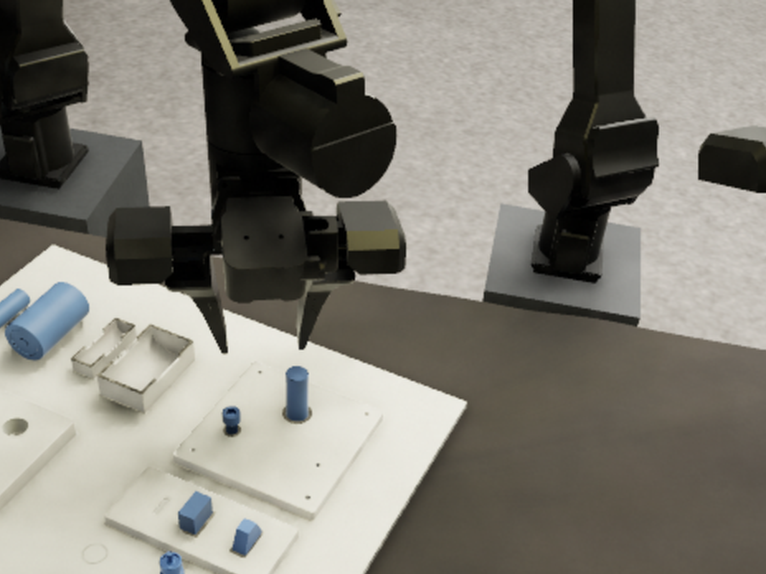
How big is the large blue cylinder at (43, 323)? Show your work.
Actual size ≈ 6.6 cm
Opposite edges: (16, 351), (78, 288)
Size in pixels = √((78 − 16)² + (351 − 288)²) = 88 px
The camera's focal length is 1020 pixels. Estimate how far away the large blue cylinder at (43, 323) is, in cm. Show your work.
Depth = focal length × actual size / size in pixels = 1020 × 6.6 / 88 = 76.5 cm
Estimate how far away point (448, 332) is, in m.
0.853
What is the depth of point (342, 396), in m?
0.764
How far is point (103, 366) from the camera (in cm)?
76.6
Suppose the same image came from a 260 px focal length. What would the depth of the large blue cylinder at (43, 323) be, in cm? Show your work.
Depth = focal length × actual size / size in pixels = 260 × 6.6 / 88 = 19.5 cm
